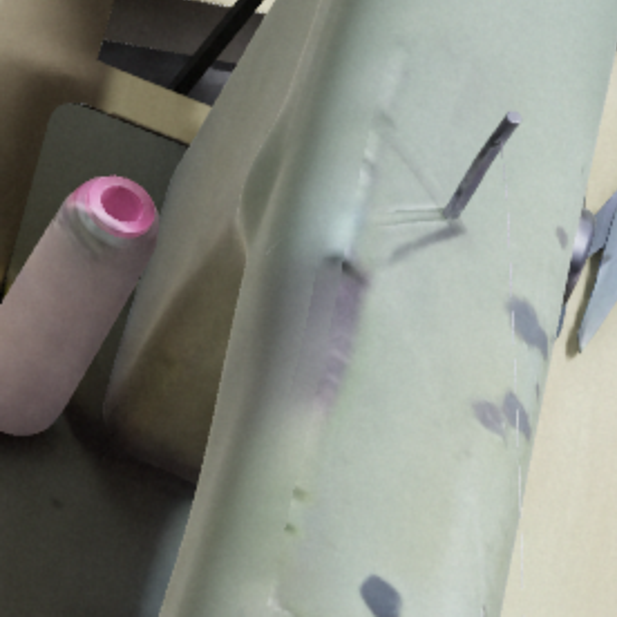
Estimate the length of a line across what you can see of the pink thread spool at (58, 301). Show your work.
Actual size ≈ 3.4 cm
Edges: (16, 277), (109, 330)
Apparent size = √((109 - 16)² + (330 - 277)²) = 107 px
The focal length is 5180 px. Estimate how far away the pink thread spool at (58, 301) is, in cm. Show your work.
Distance from the camera = focal length × actual size / apparent size = 5180 × 3.4 / 107 = 164.6 cm
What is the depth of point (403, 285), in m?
1.508
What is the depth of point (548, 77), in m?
1.589
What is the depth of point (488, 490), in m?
1.476
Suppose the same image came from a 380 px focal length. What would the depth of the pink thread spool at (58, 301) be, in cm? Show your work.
Distance from the camera = focal length × actual size / apparent size = 380 × 3.4 / 107 = 12.1 cm
